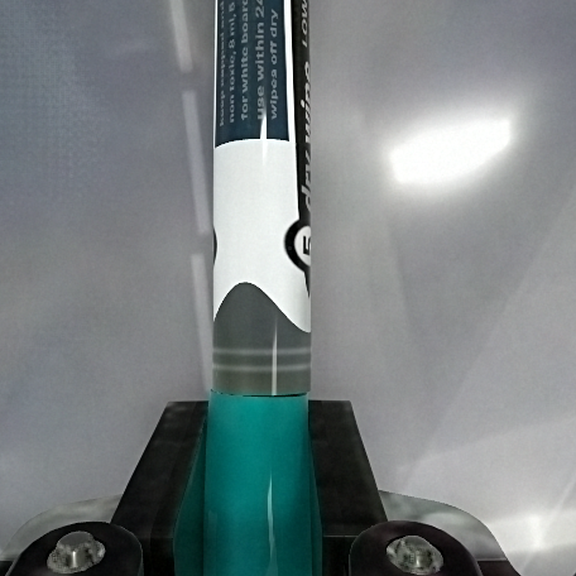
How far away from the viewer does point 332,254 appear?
0.113m

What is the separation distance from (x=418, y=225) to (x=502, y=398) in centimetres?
3.6

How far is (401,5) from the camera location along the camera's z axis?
0.372ft

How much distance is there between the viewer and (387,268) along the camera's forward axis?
112mm

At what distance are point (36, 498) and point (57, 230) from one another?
0.172ft

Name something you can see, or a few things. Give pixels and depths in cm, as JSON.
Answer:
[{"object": "marker pen", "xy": [279, 221], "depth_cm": 8.8}]

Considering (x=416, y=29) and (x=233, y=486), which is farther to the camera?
(x=416, y=29)

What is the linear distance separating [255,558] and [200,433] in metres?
0.019

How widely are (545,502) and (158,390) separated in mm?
76

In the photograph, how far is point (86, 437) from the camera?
11.2 cm

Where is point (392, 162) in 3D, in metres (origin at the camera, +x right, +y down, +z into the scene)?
(0.020, -0.024, 0.113)

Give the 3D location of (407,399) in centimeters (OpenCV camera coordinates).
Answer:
(2.3, 2.1, 11.1)

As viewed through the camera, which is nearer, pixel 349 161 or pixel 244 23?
pixel 244 23

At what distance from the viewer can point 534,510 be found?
0.355 feet

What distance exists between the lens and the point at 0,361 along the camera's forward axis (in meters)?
0.111

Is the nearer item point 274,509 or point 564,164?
point 274,509

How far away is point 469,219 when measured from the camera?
0.112m

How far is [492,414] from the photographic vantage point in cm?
10.9
